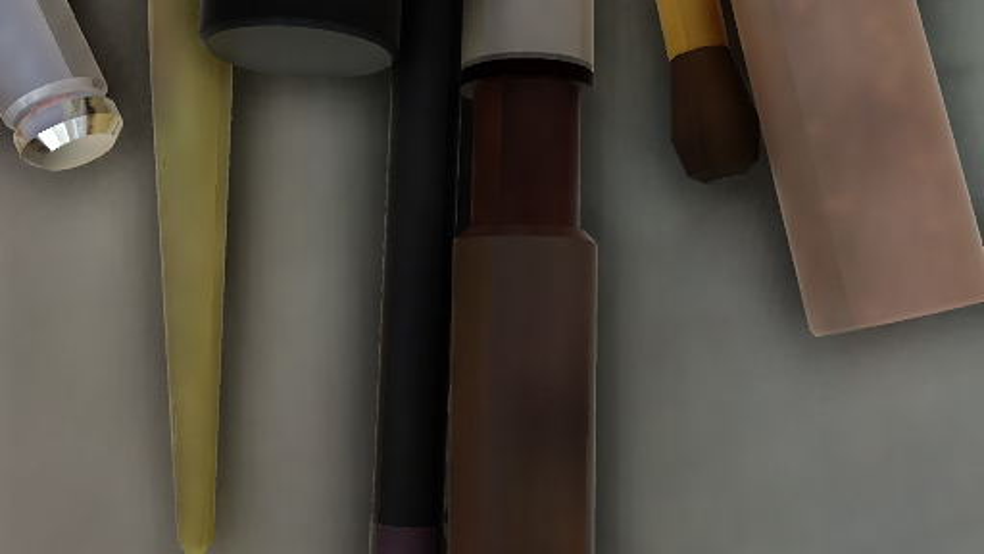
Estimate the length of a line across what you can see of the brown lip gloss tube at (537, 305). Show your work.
Real size ≈ 1.4 cm
Edge pixels: (451, 305), (595, 306)
Size in pixels = √((595 − 451)² + (306 − 305)²) = 144 px
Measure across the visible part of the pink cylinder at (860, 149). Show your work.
Real size ≈ 1.6 cm
Edge pixels: (772, 171), (951, 128)
Size in pixels = √((951 − 772)² + (171 − 128)²) = 184 px
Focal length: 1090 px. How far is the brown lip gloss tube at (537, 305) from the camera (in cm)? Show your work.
Depth = focal length × real size / size in pixels = 1090 × 1.4 / 144 = 10.6 cm
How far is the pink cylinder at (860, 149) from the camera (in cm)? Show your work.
Depth = focal length × real size / size in pixels = 1090 × 1.6 / 184 = 9.5 cm
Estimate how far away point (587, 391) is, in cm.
10.4
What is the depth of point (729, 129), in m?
0.11
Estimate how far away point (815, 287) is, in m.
0.10
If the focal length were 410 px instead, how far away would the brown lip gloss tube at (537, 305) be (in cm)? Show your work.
Depth = focal length × real size / size in pixels = 410 × 1.4 / 144 = 4.0 cm
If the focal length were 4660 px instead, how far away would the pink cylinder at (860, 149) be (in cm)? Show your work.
Depth = focal length × real size / size in pixels = 4660 × 1.6 / 184 = 40.5 cm
